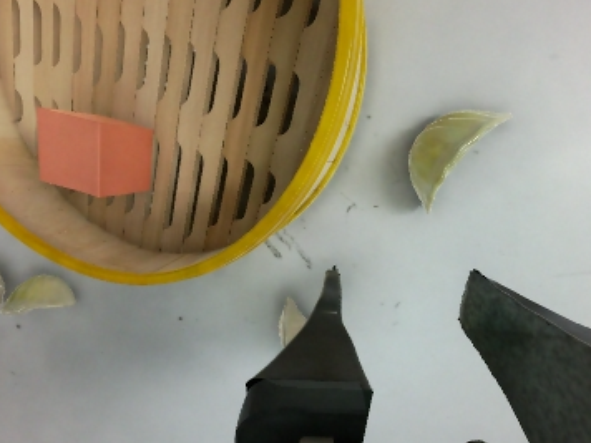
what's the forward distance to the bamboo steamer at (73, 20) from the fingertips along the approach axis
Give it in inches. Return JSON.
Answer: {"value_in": 3.2}
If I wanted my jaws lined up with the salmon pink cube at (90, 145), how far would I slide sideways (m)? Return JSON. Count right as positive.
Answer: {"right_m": -0.139}
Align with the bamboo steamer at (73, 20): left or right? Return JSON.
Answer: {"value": "left"}
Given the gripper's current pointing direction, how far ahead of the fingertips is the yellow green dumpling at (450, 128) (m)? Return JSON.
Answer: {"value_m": 0.039}
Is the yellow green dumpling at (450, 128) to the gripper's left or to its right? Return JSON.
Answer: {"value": "right"}
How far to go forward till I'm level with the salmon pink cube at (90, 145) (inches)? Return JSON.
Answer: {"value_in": 1.2}
